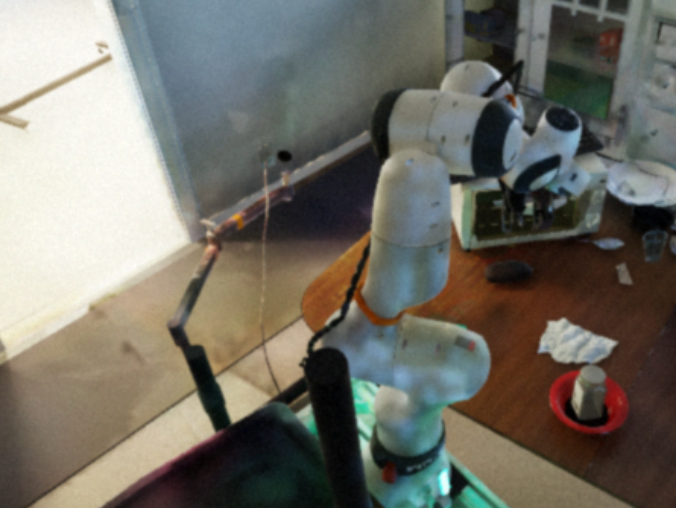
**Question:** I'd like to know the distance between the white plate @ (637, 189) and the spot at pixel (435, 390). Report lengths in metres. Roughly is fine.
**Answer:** 1.2

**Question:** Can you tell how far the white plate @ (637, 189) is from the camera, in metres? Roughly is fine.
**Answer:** 1.8

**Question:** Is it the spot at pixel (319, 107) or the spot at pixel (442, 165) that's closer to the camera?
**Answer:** spot at pixel (442, 165)

